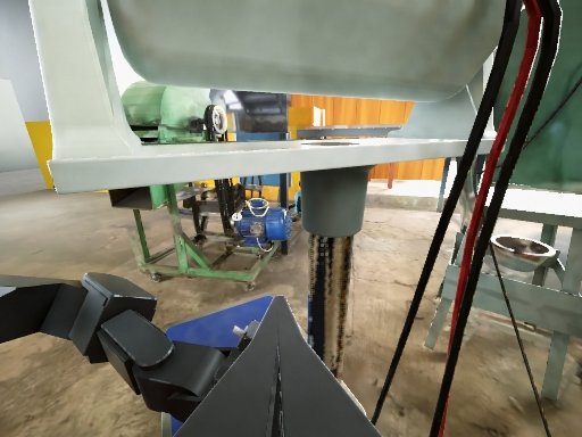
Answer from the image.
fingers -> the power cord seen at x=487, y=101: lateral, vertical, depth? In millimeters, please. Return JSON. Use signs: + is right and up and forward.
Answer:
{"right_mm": 107, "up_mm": 79, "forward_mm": 56}
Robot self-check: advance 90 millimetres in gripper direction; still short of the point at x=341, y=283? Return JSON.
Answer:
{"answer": false}
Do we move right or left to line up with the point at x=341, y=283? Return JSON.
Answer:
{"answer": "right"}
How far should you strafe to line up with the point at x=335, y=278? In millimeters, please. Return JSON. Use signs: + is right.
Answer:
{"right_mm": 42}
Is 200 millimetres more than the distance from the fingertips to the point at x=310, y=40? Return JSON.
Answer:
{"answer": true}
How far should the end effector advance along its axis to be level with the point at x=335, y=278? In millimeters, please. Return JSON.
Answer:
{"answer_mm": 70}
